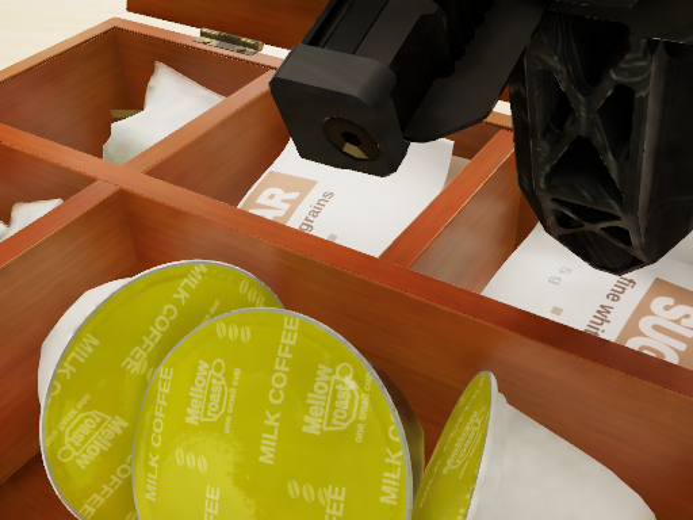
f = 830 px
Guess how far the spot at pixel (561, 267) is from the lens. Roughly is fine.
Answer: about 0.18 m
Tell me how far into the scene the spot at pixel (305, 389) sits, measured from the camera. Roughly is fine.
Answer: about 0.13 m
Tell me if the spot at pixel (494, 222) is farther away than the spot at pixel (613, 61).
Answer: yes
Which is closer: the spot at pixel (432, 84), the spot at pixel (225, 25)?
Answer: the spot at pixel (432, 84)
